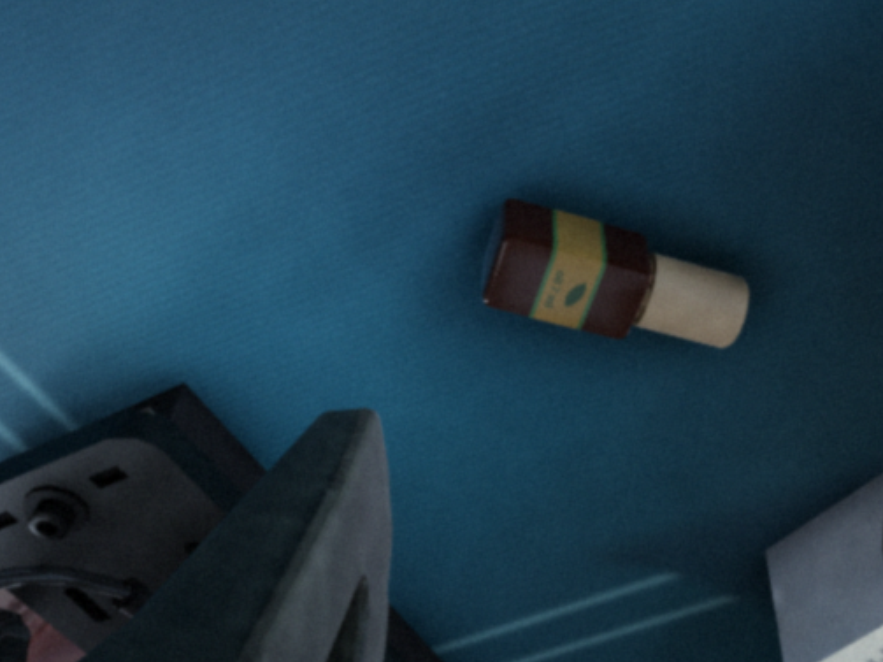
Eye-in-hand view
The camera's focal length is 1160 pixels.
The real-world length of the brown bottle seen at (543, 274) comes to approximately 3.7 cm.
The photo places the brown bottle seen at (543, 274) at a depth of 24.9 cm.
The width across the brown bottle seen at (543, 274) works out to 2.5 cm.
